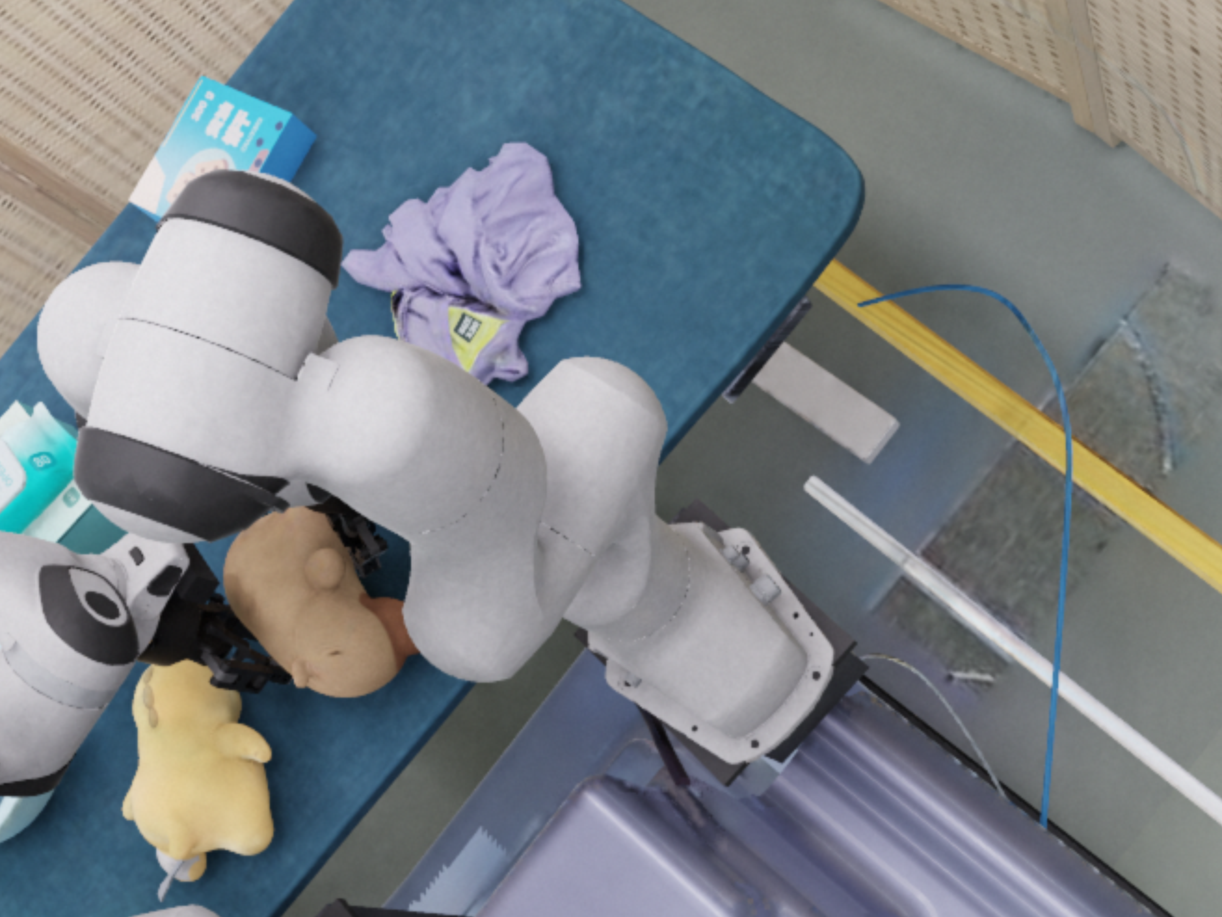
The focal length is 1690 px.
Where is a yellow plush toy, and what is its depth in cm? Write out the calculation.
Position in the image: (183, 756)
Edge pixels: (147, 667), (225, 849)
Apparent size = √((225 − 147)² + (849 − 667)²) = 198 px
Physical size ≈ 18.9 cm
Distance from the camera = focal length × physical size / apparent size = 1690 × 18.9 / 198 = 161.3 cm
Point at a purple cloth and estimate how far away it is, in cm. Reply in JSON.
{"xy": [432, 255], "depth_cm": 169.2}
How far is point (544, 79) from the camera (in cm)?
175.6
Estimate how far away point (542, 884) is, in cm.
148.8
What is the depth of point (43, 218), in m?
2.472
